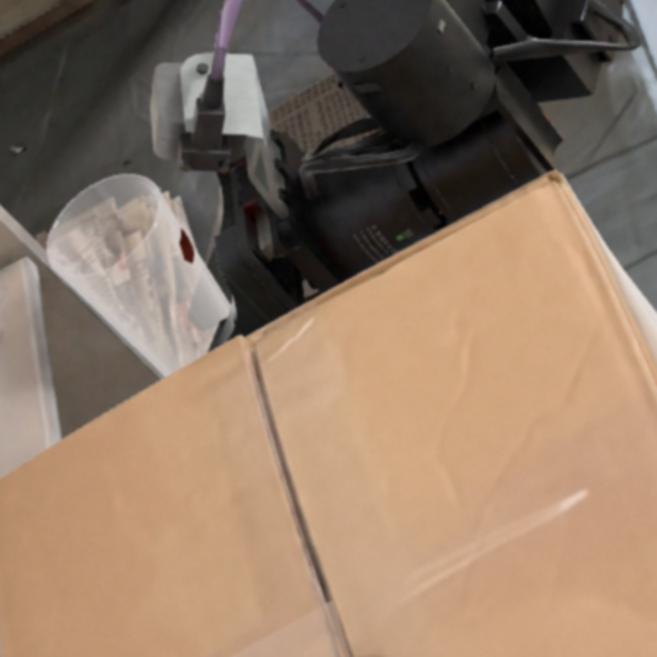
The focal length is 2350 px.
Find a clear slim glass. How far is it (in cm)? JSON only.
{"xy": [108, 244], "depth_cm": 114.0}
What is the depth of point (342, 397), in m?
0.80
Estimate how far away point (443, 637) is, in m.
0.72
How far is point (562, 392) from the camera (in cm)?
74.8
